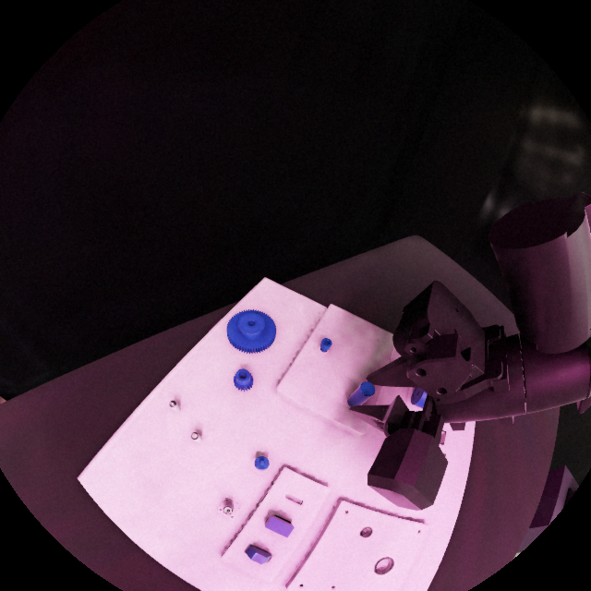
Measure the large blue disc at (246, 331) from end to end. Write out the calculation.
True span: about 6.1 cm
Endpoints: (226, 331), (276, 331)
Span in pixels = 276 - 226 = 50 px
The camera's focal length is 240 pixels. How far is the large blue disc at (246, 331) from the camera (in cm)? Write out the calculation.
Distance from the camera = focal length * true span / span in pixels = 240 * 6.1 / 50 = 29.3 cm
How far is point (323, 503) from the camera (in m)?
0.162
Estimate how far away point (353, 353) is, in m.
0.277
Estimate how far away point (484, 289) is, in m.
0.479
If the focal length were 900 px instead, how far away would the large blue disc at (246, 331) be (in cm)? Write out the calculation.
Distance from the camera = focal length * true span / span in pixels = 900 * 6.1 / 50 = 109.8 cm
